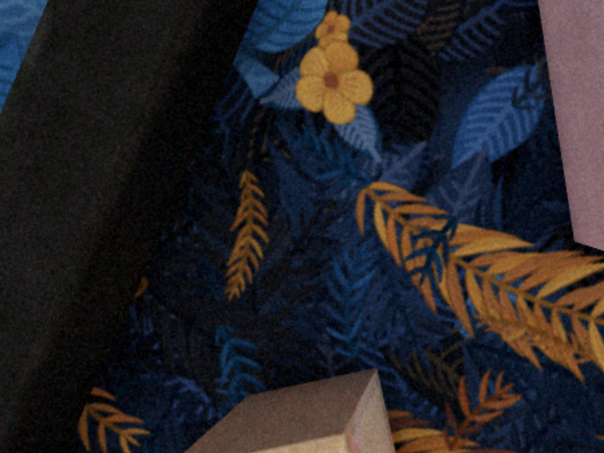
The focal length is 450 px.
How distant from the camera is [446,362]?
18.8 cm

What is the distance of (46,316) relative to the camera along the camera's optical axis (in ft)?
0.644

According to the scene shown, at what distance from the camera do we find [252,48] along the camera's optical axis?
0.700 ft

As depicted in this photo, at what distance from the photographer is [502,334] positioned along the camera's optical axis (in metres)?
0.179

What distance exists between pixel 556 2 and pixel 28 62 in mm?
192

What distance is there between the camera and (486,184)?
0.586ft

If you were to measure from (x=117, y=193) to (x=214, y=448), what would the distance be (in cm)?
9.7

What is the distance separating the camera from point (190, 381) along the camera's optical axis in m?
0.228

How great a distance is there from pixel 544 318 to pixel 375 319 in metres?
0.073

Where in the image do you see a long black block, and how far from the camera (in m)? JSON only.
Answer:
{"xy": [131, 129], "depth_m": 0.184}

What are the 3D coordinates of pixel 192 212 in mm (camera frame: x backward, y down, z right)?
(-226, -7, -42)

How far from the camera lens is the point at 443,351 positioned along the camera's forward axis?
188 millimetres

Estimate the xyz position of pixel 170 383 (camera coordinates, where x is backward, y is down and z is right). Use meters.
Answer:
(-0.231, 0.069, -0.050)

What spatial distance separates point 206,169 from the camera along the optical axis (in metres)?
0.223
